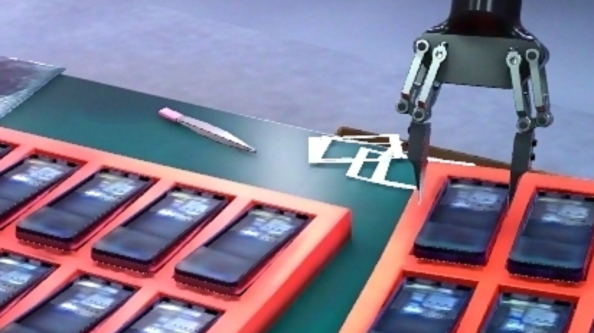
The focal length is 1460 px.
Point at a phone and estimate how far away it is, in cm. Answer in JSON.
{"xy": [444, 232], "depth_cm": 106.2}
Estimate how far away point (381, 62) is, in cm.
297.9
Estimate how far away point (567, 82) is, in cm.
285.7
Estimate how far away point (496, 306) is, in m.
1.00
